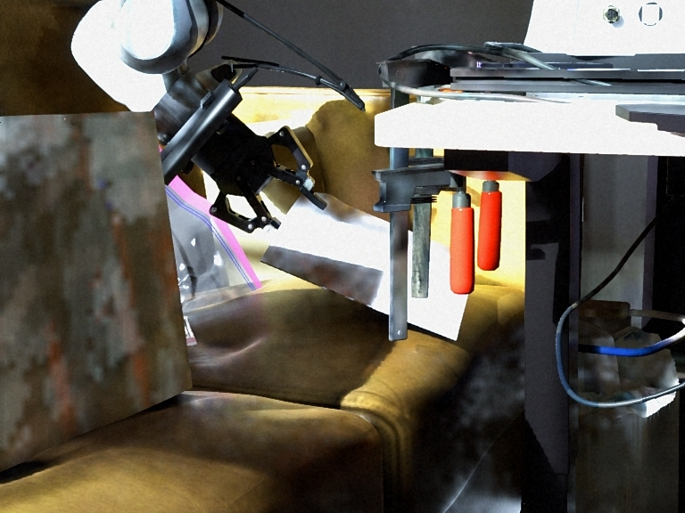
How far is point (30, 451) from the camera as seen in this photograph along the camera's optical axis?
1.15 m

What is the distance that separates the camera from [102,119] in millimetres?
1302

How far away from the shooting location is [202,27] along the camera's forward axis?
5.474ft

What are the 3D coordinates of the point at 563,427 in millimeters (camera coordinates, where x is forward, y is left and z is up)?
(1691, -249, -193)

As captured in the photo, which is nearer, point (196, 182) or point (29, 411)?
point (29, 411)

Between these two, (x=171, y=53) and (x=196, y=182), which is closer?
(x=171, y=53)

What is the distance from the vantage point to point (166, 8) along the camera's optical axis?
5.288 feet

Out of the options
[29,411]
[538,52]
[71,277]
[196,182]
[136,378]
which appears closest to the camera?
[29,411]

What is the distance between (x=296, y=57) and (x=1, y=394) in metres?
2.34

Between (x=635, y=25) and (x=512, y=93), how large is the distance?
172 millimetres

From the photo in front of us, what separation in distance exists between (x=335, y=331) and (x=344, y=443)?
0.32 metres

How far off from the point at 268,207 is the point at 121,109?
9.35 inches

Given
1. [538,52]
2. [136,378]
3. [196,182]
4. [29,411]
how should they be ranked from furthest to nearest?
[196,182]
[538,52]
[136,378]
[29,411]

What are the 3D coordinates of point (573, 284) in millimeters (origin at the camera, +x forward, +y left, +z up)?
(1690, -260, -32)

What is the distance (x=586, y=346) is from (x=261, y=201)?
1.802 ft

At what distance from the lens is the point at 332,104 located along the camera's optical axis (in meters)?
2.01

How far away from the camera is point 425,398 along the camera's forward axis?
149.0 centimetres

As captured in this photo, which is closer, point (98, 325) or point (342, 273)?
point (98, 325)

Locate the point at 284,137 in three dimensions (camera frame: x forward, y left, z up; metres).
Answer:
(1.757, 0.068, 0.140)

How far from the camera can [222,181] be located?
1774 mm

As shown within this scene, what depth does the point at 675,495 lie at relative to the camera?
7.378 ft

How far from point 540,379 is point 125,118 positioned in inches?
23.74

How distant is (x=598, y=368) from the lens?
2.21 metres
